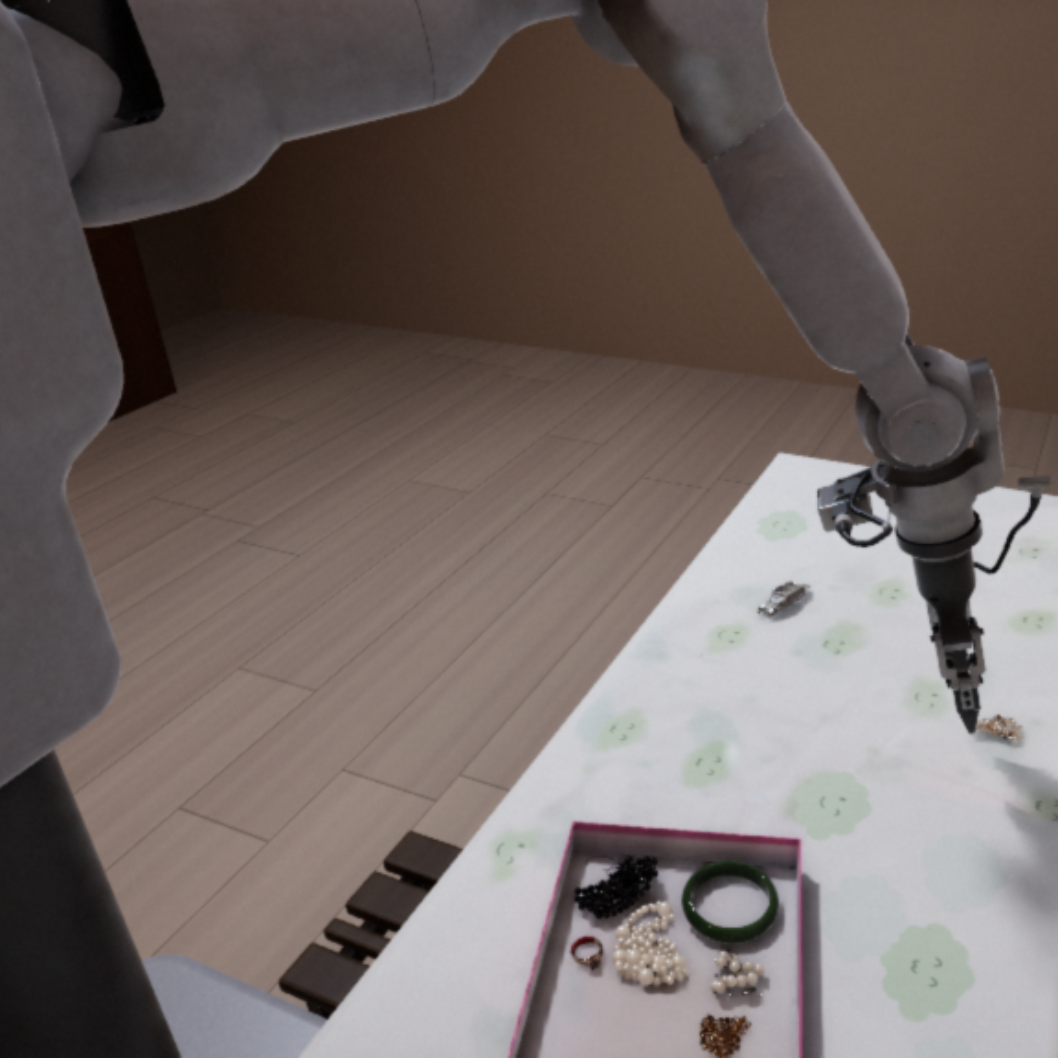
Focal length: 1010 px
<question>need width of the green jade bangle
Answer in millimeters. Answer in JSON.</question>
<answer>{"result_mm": 75}</answer>
